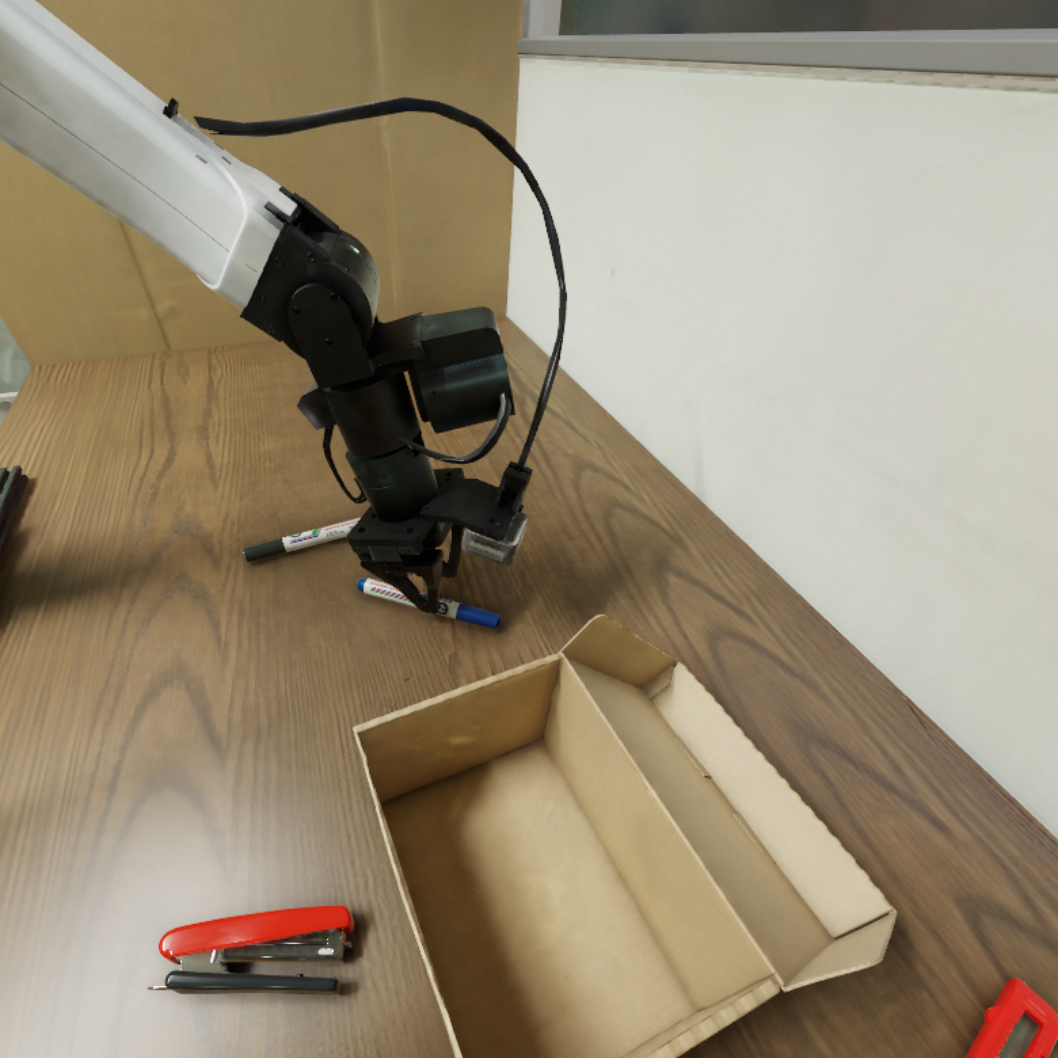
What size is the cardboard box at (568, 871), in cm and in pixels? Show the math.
Physical size ≈ 25.9 cm
Opposite edges: (422, 954), (766, 760)
Size in the image = √((766 − 422)² + (954 − 760)²) = 395 px
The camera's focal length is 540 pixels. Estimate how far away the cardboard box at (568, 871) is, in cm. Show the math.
Distance = focal length × physical size / size in the image = 540 × 25.9 / 395 = 35.4 cm
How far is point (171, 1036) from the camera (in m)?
0.29
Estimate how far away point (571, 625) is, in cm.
49.7
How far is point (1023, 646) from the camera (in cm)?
36.5
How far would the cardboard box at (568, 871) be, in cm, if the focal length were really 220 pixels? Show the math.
Distance = focal length × physical size / size in the image = 220 × 25.9 / 395 = 14.4 cm
